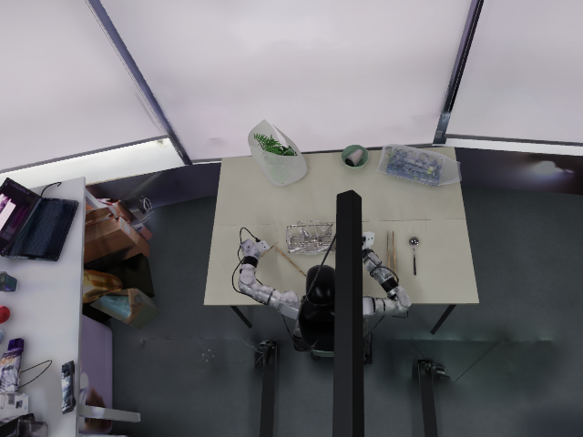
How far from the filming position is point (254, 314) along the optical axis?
2.791 metres

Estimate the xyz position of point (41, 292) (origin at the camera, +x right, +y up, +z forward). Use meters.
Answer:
(-1.228, -0.365, 2.214)

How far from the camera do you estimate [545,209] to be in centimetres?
287.3

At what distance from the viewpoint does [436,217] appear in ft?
6.882

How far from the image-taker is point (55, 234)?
2.332 meters

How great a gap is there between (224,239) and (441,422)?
151.4 cm

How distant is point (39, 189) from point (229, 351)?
4.648 ft

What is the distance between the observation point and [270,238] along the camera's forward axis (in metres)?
2.148

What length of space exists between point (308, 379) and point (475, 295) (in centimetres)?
112.8

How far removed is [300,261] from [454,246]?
696 millimetres

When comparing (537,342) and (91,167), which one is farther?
(91,167)

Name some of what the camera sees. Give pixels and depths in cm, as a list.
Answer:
- clear plastic bag [410,158]: 212.3 cm
- laptop [32,239]: 233.3 cm
- bagged potted plant [283,171]: 207.8 cm
- silver wire basket [305,248]: 208.0 cm
- green bowl [345,151]: 226.8 cm

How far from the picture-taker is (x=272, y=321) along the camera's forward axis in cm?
275.7

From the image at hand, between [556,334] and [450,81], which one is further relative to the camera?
[556,334]

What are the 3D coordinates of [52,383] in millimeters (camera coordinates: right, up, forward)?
(-1064, -736, 2007)

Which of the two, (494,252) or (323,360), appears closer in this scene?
(323,360)

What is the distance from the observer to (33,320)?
215.5 cm

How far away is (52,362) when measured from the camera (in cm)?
205.0
